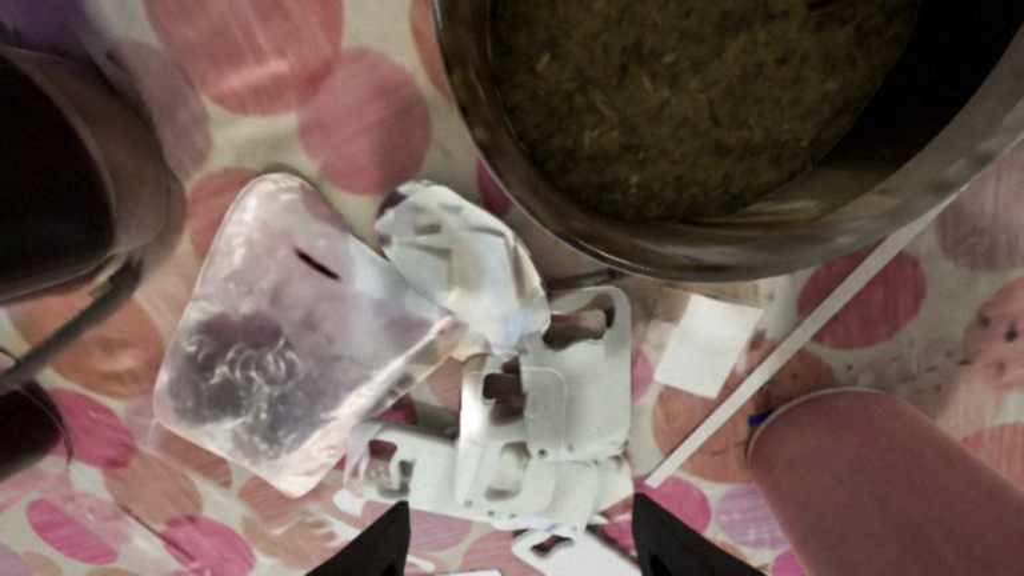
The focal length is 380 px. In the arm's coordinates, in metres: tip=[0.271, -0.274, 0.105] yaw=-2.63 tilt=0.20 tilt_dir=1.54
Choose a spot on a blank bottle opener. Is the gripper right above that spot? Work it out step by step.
Blank bottle opener: at (576, 410)
Going straight down, the gripper lands at: (531, 398)
Offset right in the picture ≈ 0.021 m
Offset up in the picture ≈ -0.006 m
Picture right, in the arm's axes = (cos(yaw), sin(yaw)) = (cos(-2.63), sin(-2.63)) = (-0.872, -0.490)
Picture up, in the arm's axes = (-sin(yaw), cos(yaw)) = (0.490, -0.872)
Move = offset right × picture right + offset up × picture up = 0.021 × (-0.872, -0.490) + (-0.006) × (0.490, -0.872) = (-0.021, -0.005) m
Goal = tip + move = (0.271, -0.274) + (-0.021, -0.005) = (0.250, -0.279) m
Distance to move = √((-0.021)² + (-0.005)²) = 0.022 m
Lined up (within 0.02 m)? 0.022 ≥ 0.02, so no
